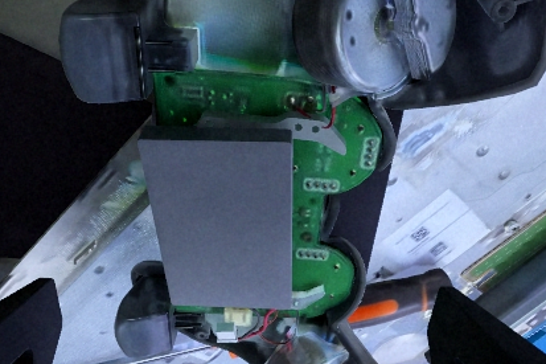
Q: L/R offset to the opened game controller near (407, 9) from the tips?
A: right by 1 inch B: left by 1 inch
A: A
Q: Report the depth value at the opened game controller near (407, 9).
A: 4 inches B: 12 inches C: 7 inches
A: A
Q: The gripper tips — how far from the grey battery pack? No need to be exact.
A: 1 inch
